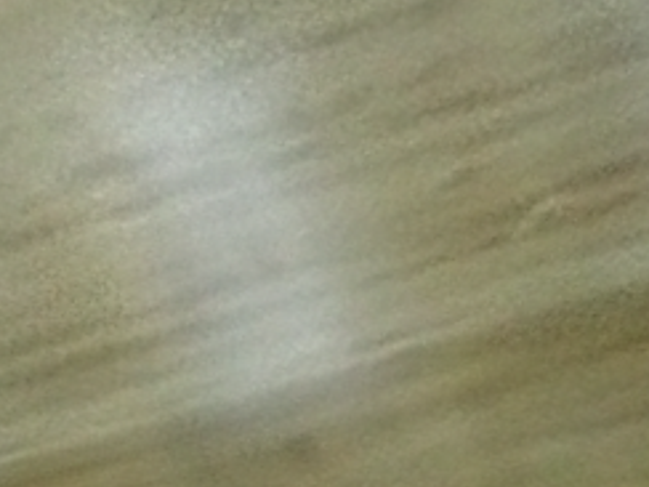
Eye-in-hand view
How far into the scene is the spot at column 519, row 86, counting from the camera? In inches, please. Format: JSON
Answer:
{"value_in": 7.4}
Need depth of the spot at column 440, row 195 from the camera. In inches, please. Format: JSON
Answer:
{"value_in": 7.6}
Any idea how far the spot at column 83, row 427 is from the spot at column 440, row 195? In inches, please. Format: JSON
Answer:
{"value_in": 3.4}
Check whether the distance from the camera to the spot at column 14, row 153 is below 17 inches. Format: JSON
Answer:
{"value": true}
What's the distance from my viewpoint to the spot at column 394, row 307? In inches, please. Format: JSON
Answer:
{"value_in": 7.9}
Not the pixel distance, the real one: how far is the spot at column 14, row 153 from the spot at column 394, row 307? In inches, please. Format: JSON
Answer:
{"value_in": 3.0}
What's the camera depth reading for the spot at column 83, row 427? In inches, please. Format: JSON
Answer:
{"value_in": 8.2}
